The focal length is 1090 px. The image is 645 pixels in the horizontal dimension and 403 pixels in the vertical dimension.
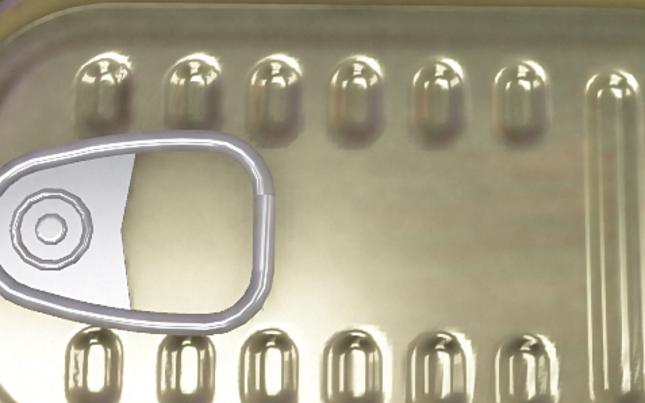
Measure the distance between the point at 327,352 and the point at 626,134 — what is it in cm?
4.1

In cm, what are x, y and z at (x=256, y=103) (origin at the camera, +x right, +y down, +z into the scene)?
(-0.7, -1.1, 12.1)

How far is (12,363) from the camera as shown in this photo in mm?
115

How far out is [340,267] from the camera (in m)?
0.118

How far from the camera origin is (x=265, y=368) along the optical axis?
11.7 centimetres

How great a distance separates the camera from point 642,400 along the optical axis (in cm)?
11.7

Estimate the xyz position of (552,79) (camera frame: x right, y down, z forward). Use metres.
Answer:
(0.025, -0.013, 0.123)

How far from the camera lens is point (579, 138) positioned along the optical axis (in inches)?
4.79

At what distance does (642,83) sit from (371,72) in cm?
3.0

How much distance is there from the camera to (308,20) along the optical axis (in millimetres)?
123

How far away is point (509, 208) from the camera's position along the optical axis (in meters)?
0.120

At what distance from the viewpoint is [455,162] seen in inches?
4.75

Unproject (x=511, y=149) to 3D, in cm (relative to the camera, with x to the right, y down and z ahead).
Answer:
(2.1, -0.6, 12.1)

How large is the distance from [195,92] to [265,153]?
0.011 m

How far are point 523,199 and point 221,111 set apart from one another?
0.035 m

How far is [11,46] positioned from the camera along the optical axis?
0.121 m

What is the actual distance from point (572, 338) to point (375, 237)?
0.024 m
